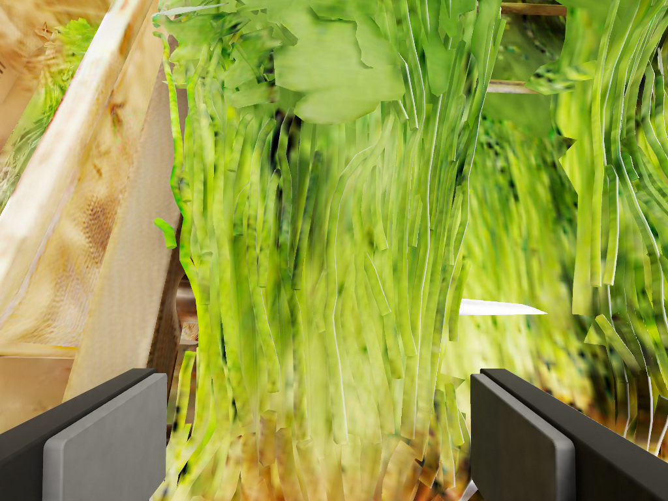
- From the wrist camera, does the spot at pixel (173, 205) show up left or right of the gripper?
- left
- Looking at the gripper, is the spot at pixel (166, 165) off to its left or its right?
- left
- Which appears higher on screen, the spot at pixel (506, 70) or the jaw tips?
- the spot at pixel (506, 70)
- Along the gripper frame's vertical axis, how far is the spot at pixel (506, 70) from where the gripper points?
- up 14.3cm
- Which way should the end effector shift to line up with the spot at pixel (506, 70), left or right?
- right
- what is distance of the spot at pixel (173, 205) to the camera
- ~14.9cm
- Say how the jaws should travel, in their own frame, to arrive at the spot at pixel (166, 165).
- left 6.8cm, up 8.3cm, forward 6.1cm
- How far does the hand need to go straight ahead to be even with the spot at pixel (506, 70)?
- ~9.6cm
